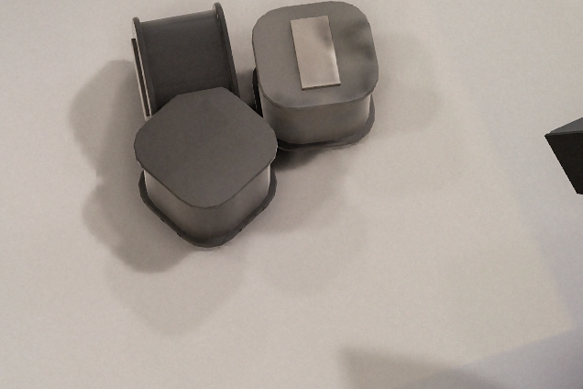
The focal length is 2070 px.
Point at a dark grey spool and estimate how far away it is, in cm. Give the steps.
Location: (313, 107)
Endpoints: (306, 3), (324, 147)
Span in the image = sqrt((324 - 306)**2 + (147 - 3)**2) = 145 px
Real span ~ 3.3 cm
Depth = focal length * real span / span in the image = 2070 * 3.3 / 145 = 47.1 cm
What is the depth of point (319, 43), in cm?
46.3
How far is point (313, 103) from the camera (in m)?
0.46
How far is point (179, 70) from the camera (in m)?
0.46
